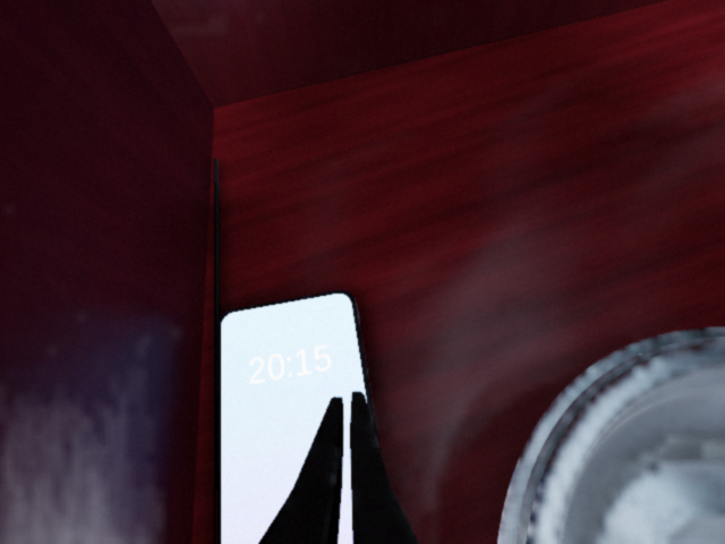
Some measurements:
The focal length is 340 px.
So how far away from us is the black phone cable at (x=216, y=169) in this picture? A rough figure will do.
Its depth is about 23 centimeters.

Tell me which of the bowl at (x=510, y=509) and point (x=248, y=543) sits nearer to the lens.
the bowl at (x=510, y=509)

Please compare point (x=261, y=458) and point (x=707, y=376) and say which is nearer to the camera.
Point (x=707, y=376), I think.

